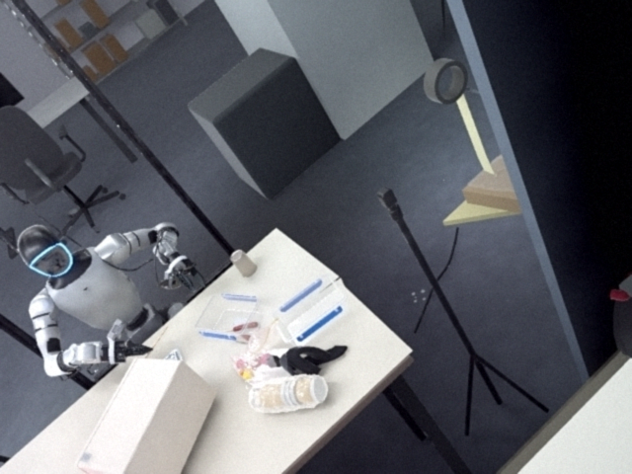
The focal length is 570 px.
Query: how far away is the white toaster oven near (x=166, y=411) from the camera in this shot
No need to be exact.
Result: roughly 139 centimetres
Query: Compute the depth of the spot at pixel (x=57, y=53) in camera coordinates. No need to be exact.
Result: roughly 222 centimetres
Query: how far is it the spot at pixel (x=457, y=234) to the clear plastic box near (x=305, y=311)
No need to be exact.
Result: roughly 123 centimetres
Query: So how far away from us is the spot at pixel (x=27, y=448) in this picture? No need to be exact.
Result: roughly 179 centimetres
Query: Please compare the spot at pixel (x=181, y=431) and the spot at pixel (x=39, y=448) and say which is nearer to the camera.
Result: the spot at pixel (x=181, y=431)
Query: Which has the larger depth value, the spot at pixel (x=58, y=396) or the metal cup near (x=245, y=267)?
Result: the spot at pixel (x=58, y=396)
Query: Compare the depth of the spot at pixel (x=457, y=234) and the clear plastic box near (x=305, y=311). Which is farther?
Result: the spot at pixel (x=457, y=234)
